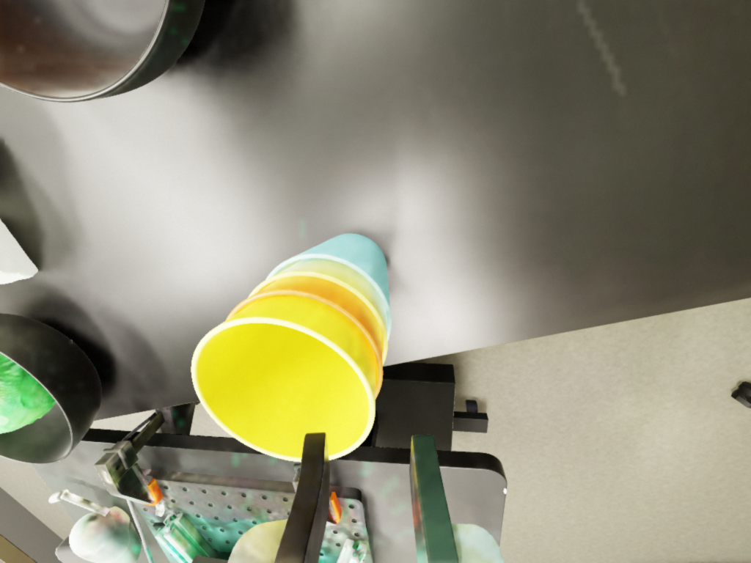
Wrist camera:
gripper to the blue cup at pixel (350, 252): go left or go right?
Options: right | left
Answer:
left
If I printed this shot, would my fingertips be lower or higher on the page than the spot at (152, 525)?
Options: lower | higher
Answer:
higher
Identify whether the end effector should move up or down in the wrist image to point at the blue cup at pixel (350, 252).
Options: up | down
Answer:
up
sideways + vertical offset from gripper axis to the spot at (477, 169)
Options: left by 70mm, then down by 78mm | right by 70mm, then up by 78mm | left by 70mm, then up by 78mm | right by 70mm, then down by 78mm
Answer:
right by 70mm, then up by 78mm
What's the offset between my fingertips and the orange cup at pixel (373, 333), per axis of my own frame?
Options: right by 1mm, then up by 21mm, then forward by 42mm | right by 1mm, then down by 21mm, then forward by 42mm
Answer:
right by 1mm, then up by 21mm, then forward by 42mm
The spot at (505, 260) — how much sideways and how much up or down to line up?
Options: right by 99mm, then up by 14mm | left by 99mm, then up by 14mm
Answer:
right by 99mm, then up by 14mm
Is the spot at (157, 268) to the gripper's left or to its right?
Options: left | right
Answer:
left
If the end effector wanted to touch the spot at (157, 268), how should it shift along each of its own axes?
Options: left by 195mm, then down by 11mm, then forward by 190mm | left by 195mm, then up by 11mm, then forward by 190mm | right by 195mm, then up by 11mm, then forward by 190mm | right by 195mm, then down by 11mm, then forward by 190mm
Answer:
left by 195mm, then down by 11mm, then forward by 190mm
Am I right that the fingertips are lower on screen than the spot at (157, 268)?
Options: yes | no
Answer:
yes
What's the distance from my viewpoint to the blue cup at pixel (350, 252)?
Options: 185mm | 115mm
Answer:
185mm
